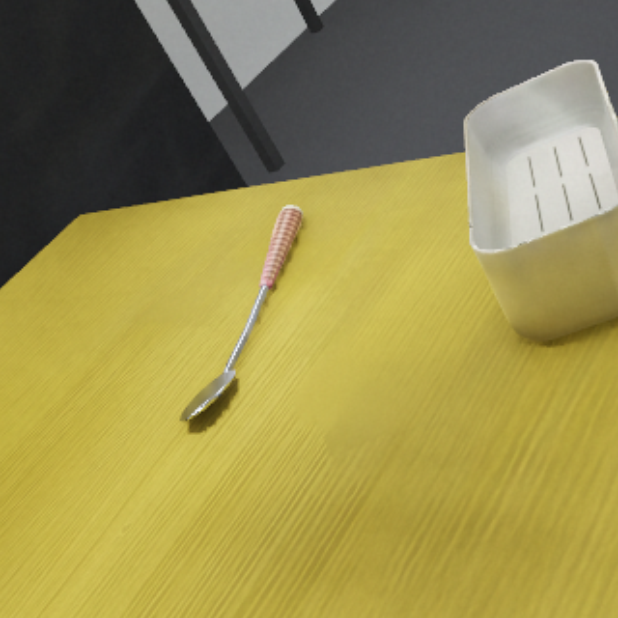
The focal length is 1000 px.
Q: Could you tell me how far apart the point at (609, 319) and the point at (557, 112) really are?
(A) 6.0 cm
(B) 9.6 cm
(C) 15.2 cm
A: (C) 15.2 cm
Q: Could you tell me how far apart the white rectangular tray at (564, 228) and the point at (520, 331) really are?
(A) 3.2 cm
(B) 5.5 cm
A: (B) 5.5 cm
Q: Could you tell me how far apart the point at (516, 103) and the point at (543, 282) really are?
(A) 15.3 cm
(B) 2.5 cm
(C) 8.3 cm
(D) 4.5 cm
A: (A) 15.3 cm
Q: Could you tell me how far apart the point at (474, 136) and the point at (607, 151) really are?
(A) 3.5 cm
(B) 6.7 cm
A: (B) 6.7 cm
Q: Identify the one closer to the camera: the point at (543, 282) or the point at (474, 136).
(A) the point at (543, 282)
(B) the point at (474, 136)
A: (A) the point at (543, 282)
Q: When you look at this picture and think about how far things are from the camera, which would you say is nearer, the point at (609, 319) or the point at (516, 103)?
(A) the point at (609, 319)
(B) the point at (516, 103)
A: (A) the point at (609, 319)
